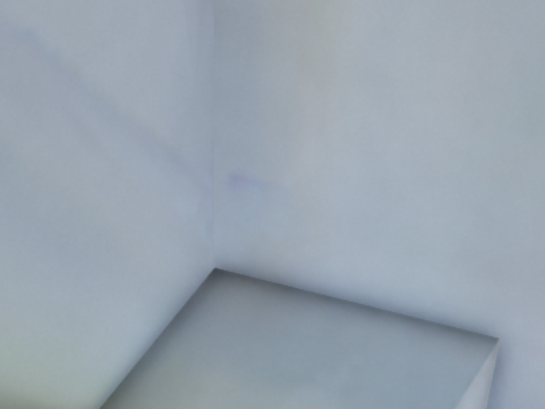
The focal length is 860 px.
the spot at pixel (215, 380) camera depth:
300 millimetres.
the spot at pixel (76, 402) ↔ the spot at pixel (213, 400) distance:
45 millimetres.
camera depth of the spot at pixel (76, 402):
272 millimetres.
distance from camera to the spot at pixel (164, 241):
306 millimetres.
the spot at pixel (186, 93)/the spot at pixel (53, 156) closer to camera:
The spot at pixel (53, 156).
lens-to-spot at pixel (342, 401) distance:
291 millimetres.
